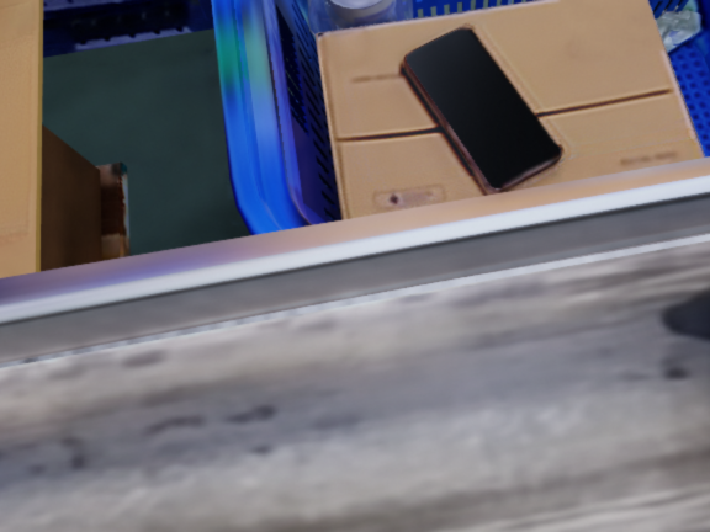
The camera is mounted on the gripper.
Between the spot at <195, 88> and the black phone at <513, 138>, the distance is 101.3 cm.
The distance between the lens and the spot at <406, 527> is 19.9 cm.
Between the spot at <195, 88> and the black phone at <513, 138>, the nearer to the camera turns out to be the black phone at <513, 138>.
The depth of the spot at <142, 190> is 123.0 cm.
The z-distance from the camera to the spot at <620, 419> is 20.0 cm.
The depth of the spot at <620, 181> is 22.9 cm.
The camera depth at the spot at <692, 452> is 19.4 cm.
The spot at <444, 333> lies at roughly 21.7 cm from the camera.
